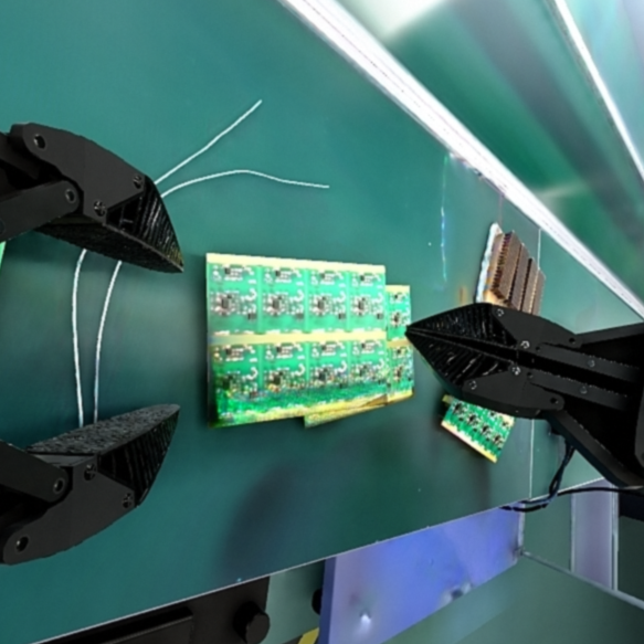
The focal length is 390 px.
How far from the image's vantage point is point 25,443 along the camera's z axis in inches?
6.91

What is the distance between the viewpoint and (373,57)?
0.327 meters

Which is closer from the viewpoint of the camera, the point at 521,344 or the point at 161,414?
the point at 161,414

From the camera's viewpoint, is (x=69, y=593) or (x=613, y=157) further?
(x=613, y=157)

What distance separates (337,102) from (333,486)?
0.299 meters

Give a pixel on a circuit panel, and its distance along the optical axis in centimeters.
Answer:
(297, 360), 24.1 centimeters

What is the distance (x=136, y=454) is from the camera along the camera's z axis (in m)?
0.141

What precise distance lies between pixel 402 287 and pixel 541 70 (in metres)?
0.529

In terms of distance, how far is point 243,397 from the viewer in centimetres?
22.6

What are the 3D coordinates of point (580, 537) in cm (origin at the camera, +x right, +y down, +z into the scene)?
(104.2, 86.8, 153.0)

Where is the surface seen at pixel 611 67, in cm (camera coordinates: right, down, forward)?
(68.2, -59.9, 89.0)

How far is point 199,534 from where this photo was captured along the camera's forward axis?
22.5 centimetres

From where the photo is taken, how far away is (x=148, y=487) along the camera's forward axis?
0.494 ft

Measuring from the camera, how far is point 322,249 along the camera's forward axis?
0.955 feet

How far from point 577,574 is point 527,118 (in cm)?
177.3

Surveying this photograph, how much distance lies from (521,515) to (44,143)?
6.810 ft

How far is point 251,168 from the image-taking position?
25.4 centimetres

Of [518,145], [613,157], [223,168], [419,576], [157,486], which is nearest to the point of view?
[157,486]
